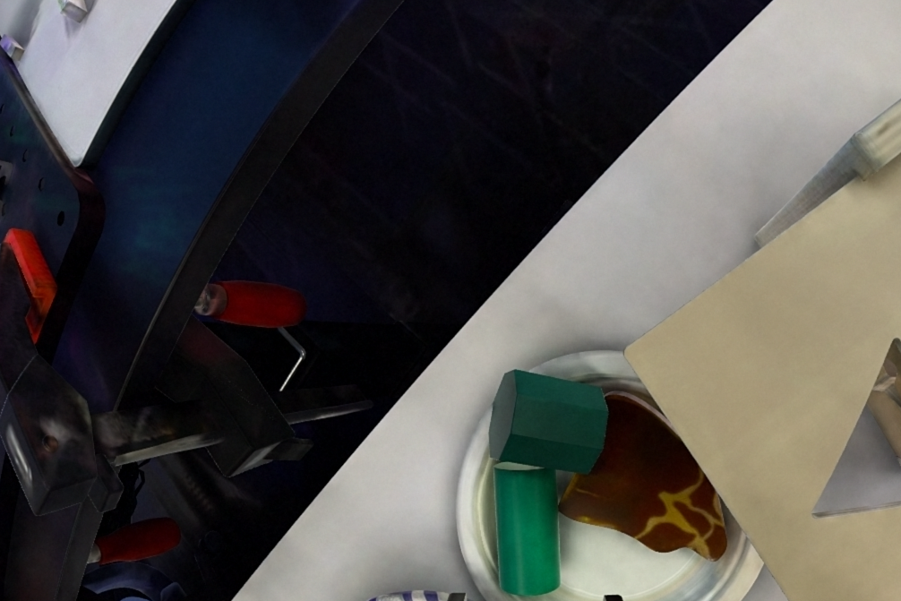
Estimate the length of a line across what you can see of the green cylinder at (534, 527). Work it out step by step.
True span ≈ 2.9 cm
Edge pixels: (496, 529), (558, 527)
Span in pixels = √((558 − 496)² + (529 − 527)²) = 62 px
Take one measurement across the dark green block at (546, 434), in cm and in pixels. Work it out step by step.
True span ≈ 3.7 cm
Edge pixels: (541, 467), (556, 378)
Span in pixels = √((556 − 541)² + (467 − 378)²) = 90 px
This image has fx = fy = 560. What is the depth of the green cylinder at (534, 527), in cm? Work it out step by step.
Distance = focal length × true span ÷ span in pixels = 560 × 2.9 ÷ 62 = 26.2 cm
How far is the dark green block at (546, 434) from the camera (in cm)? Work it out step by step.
Distance = focal length × true span ÷ span in pixels = 560 × 3.7 ÷ 90 = 23.0 cm
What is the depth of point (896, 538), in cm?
11.8
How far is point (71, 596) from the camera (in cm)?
17.9
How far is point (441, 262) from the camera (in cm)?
107.6
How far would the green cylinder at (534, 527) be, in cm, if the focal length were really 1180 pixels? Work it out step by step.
Distance = focal length × true span ÷ span in pixels = 1180 × 2.9 ÷ 62 = 55.2 cm
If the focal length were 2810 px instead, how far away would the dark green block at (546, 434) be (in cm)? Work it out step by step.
Distance = focal length × true span ÷ span in pixels = 2810 × 3.7 ÷ 90 = 115.5 cm
